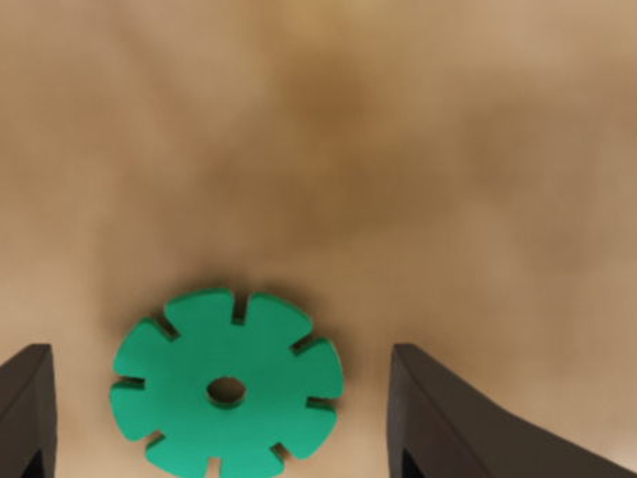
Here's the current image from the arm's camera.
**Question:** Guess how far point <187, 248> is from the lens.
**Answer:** ~19.4 centimeters

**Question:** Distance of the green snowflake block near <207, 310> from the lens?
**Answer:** ~19.5 centimeters

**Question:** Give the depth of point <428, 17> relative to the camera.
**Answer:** ~18.0 centimeters

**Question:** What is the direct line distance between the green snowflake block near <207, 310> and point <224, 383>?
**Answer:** ~1.4 centimeters

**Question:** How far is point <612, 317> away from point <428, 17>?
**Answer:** ~5.3 centimeters

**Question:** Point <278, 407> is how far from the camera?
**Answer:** ~20.4 centimeters

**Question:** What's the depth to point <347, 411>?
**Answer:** ~20.8 centimeters

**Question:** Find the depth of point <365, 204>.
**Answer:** ~19.2 centimeters

